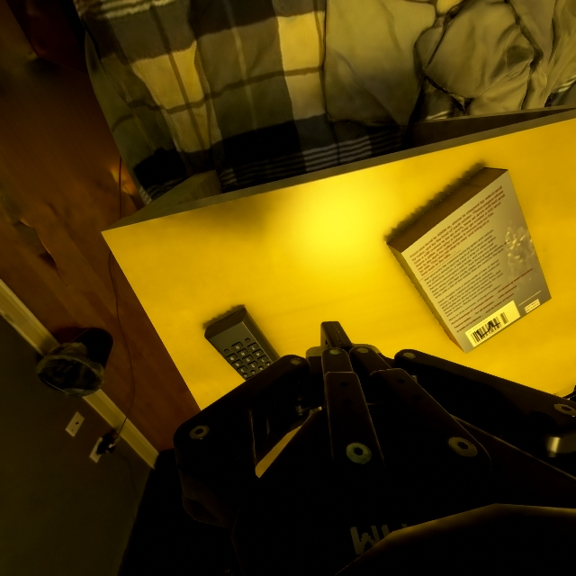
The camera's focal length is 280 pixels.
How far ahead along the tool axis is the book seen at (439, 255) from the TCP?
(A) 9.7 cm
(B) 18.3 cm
A
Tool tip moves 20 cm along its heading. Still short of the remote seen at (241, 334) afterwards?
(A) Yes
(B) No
B
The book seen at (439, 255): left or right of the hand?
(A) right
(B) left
A
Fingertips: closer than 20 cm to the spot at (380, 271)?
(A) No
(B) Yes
B
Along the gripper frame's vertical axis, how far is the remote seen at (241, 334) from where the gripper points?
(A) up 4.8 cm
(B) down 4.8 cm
B
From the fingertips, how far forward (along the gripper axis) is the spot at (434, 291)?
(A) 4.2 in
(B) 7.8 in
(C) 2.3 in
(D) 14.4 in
A
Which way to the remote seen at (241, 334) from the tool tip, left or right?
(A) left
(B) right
A
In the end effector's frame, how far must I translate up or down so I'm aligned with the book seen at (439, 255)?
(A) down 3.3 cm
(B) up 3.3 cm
B
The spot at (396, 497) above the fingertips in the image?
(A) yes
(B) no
B
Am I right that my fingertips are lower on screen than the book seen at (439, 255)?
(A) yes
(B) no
A
